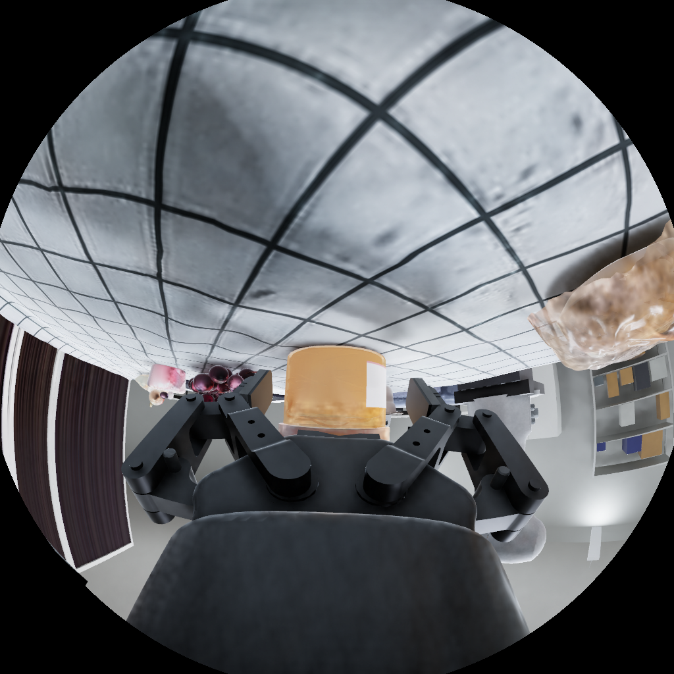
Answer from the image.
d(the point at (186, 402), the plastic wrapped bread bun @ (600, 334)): 17.0 centimeters.
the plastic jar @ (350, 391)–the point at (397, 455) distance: 9.0 centimeters.
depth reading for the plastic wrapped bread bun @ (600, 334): 5.1 centimeters.
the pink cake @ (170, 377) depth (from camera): 29.8 centimeters.
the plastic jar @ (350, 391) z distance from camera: 15.2 centimeters.
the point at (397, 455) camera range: 6.2 centimeters.
